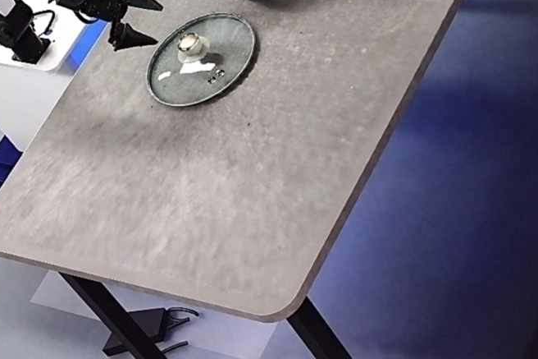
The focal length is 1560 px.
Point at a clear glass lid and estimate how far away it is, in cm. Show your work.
Pixel: (218, 30)
Opposite edges: (150, 93), (251, 26)
Apparent span = sqrt((251 - 150)^2 + (93 - 26)^2) = 121 px
True span ≈ 23.5 cm
Distance from the camera = focal length * true span / apparent span = 1560 * 23.5 / 121 = 303.0 cm
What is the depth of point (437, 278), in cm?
340.6
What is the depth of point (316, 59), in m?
2.909
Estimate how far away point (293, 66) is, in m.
2.923
